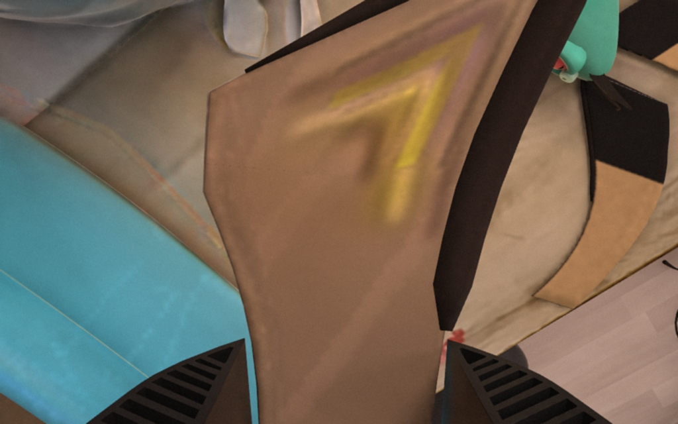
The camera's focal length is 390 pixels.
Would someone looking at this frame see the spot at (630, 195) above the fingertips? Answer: Yes.
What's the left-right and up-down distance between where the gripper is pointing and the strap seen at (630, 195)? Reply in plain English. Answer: Aiming the tool tip at the strap seen at (630, 195) without moving forward requires 8.0 inches right and 0.1 inches up.
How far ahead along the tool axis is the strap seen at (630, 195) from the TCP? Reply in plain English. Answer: The remaining forward travel before the fingers are even with the strap seen at (630, 195) is 7.6 inches.
